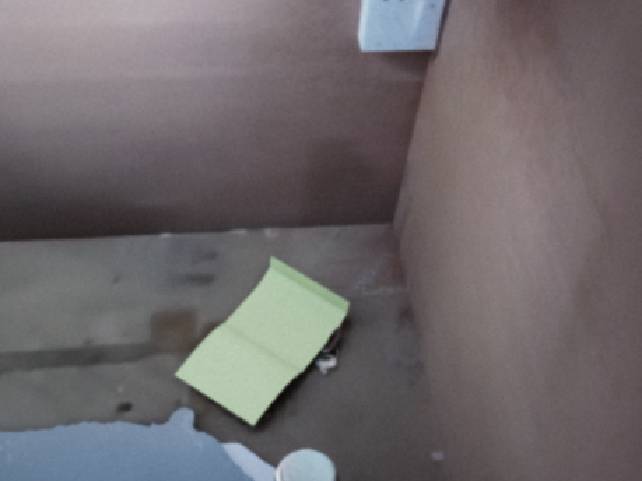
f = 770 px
Of the surface at x=546, y=378 and the surface at x=453, y=283, the camera is closer to the surface at x=546, y=378.
The estimated depth of the surface at x=90, y=446 from the camera is 35.4 inches.
The depth of the white wall socket @ x=411, y=23 is 33.2 inches.
The actual distance between the white wall socket @ x=411, y=23 and the surface at x=504, y=418 is close to 16.9 inches.
The vector from the surface at x=90, y=446 to the surface at x=274, y=339 has a length of 10.2 inches.
